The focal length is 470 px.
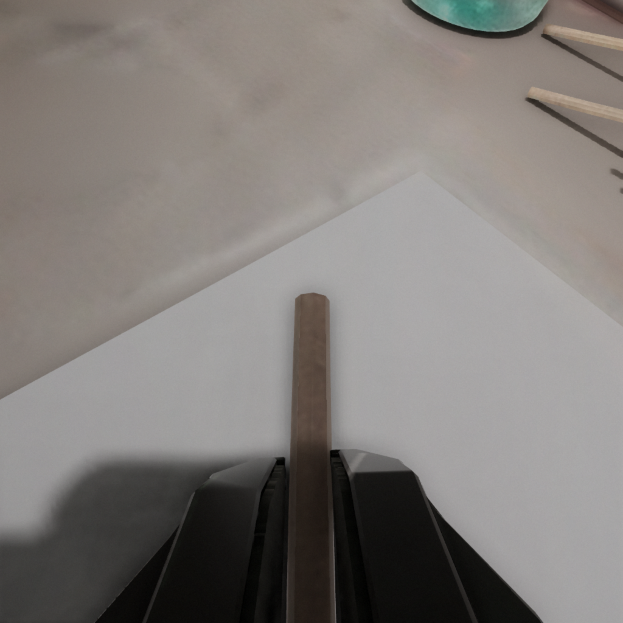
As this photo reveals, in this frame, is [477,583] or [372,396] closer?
[477,583]

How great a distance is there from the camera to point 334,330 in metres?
0.104

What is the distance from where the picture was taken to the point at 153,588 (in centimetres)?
4.5

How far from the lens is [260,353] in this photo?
0.325ft

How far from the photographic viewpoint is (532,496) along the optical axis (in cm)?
9.0

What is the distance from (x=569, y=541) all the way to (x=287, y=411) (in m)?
0.058

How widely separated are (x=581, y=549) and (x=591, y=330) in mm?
50

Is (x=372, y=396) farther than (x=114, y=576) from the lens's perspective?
Yes

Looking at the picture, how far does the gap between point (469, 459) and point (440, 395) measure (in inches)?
0.54

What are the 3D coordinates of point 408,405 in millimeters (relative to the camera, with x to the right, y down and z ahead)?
(20, 20, 97)

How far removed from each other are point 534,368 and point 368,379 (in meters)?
0.039

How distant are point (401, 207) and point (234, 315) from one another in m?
0.055

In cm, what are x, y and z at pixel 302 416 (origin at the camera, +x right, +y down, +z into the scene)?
(-0.2, 1.8, 8.1)

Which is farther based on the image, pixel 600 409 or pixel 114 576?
pixel 600 409

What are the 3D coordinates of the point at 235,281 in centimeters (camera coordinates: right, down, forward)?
(-1.7, -0.7, 10.7)

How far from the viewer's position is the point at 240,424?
9.1cm

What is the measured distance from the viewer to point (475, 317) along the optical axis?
0.110 metres

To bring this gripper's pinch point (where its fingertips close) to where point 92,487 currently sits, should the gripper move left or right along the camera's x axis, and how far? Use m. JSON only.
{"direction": "left", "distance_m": 0.039}

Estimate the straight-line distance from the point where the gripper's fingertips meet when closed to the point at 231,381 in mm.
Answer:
25

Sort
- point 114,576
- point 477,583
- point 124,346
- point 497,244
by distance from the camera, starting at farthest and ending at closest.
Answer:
point 497,244
point 124,346
point 114,576
point 477,583

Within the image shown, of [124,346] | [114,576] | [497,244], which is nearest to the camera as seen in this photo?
[114,576]

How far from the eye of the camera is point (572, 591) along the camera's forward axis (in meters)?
0.083

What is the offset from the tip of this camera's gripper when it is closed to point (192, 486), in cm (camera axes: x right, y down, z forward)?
(-2.2, 0.3, 0.3)

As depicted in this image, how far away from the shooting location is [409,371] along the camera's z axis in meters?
0.101

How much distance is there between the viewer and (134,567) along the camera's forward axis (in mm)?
77

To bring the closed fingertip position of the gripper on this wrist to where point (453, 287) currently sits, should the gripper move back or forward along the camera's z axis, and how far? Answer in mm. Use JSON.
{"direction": "forward", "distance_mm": 32}
